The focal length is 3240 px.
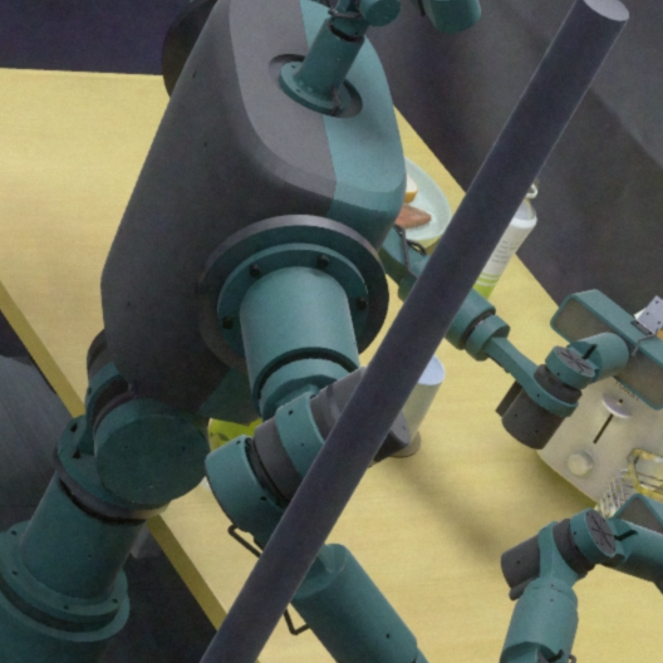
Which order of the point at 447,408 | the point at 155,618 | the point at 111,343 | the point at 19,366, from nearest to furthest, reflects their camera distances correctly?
the point at 111,343, the point at 447,408, the point at 155,618, the point at 19,366

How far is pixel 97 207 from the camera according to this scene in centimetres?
362.9

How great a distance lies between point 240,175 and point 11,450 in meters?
1.801

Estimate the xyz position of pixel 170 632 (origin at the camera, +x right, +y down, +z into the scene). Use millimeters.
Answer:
(-217, 404, 4337)

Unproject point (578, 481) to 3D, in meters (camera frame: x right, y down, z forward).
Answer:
(0.273, 0.166, 3.582)

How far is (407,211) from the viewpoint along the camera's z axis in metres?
3.888

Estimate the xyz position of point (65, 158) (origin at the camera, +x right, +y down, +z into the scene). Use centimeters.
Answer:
(-30.1, -19.6, 368.2)

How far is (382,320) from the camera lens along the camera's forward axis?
9.172 ft

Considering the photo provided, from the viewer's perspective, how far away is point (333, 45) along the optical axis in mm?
2835

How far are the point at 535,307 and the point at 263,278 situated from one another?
1182 millimetres

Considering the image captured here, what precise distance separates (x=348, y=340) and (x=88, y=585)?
57.0 cm

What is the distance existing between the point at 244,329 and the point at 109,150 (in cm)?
104.5

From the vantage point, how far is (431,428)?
140.63 inches

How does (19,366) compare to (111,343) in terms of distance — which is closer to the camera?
(111,343)

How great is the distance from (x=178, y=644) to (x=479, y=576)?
1.016 meters

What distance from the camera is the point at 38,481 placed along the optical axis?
447.2 cm

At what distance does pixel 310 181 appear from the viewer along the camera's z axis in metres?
2.750

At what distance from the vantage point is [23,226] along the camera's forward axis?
353.4 cm

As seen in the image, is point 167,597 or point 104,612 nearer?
point 104,612

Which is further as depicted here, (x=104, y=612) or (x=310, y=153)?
(x=104, y=612)

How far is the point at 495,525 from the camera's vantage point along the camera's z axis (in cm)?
347.7

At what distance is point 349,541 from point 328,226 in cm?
67.7

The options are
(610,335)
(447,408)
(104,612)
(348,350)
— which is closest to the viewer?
(348,350)
